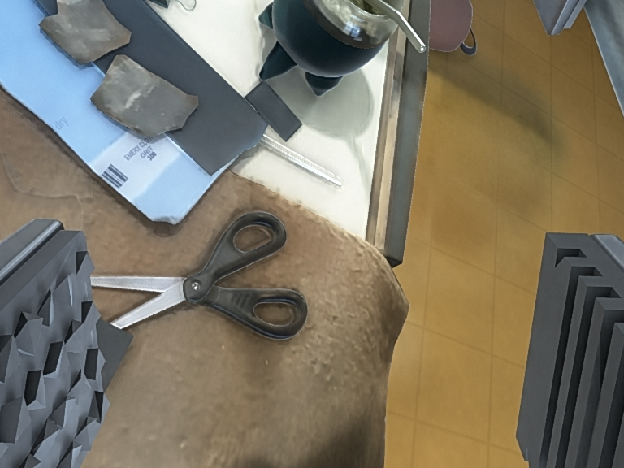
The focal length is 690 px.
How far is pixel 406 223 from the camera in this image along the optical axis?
0.66 metres

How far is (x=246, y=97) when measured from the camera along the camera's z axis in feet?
1.84

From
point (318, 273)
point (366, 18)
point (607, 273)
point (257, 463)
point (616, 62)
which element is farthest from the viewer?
point (318, 273)

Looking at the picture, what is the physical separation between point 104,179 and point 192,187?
63mm

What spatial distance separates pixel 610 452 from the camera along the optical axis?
51 millimetres

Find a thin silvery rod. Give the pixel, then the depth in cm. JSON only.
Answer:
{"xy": [333, 179], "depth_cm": 57.4}

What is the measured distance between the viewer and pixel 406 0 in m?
0.79

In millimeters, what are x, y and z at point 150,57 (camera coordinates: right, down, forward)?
(-122, -133, 520)

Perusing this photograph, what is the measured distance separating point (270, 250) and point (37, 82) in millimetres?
197

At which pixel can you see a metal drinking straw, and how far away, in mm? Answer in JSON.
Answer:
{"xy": [419, 45], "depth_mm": 459}

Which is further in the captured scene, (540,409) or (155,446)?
(155,446)

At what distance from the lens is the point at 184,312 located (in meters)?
0.47

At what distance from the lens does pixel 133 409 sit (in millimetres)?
430

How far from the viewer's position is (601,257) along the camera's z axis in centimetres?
6.0

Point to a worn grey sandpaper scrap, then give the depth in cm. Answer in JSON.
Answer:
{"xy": [159, 110], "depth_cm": 50.3}

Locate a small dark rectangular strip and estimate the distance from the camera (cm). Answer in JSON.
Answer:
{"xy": [286, 118], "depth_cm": 57.6}

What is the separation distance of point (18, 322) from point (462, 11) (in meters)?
1.96

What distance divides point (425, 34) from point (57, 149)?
0.47 m

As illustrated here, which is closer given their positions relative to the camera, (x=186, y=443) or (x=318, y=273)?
(x=186, y=443)

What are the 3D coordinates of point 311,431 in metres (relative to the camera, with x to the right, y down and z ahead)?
(0.000, 0.141, 0.489)

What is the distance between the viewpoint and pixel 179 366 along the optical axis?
0.46 metres

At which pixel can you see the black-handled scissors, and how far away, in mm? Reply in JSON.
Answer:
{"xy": [190, 288], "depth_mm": 469}
